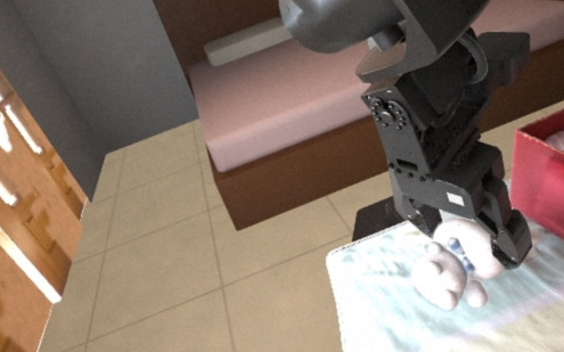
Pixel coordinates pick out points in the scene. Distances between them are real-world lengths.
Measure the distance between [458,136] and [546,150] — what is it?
21.2 centimetres

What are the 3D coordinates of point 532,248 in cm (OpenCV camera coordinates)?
(31.9, 9.3, 51.1)

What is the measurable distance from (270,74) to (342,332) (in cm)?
180.6

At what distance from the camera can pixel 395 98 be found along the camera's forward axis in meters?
0.29

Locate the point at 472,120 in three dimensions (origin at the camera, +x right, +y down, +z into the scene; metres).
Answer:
(0.163, -0.048, 0.343)

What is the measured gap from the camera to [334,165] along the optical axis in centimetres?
190.1

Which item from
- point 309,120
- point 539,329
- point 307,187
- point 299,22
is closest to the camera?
point 299,22

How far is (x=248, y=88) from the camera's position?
2167mm

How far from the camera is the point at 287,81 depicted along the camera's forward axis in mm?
2081

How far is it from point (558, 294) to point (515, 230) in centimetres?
14.7

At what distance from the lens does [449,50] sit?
29.4cm

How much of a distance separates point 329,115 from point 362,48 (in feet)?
2.00

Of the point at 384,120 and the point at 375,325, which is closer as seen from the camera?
the point at 384,120

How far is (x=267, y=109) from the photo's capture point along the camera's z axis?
184.0 centimetres

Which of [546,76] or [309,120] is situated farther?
[546,76]

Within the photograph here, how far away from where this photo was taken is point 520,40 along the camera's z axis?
0.36 meters

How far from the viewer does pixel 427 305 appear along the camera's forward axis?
485mm
